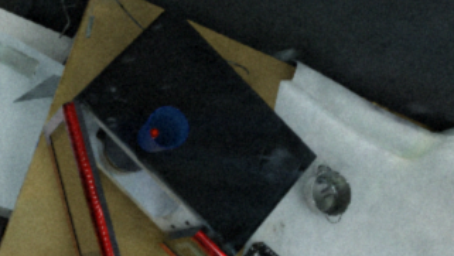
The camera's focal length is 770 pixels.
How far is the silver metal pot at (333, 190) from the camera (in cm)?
216.3
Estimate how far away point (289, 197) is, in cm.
204.2
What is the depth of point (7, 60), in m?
2.088
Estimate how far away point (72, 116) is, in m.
1.571
